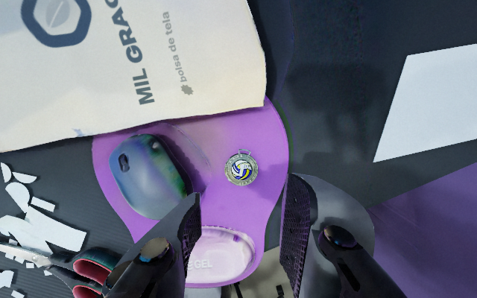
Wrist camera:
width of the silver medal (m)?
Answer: A gripper closing on the silver medal needs an opening of about 0.036 m.
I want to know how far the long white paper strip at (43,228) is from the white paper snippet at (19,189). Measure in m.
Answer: distance from the long white paper strip at (43,228) to the white paper snippet at (19,189) is roughly 0.049 m
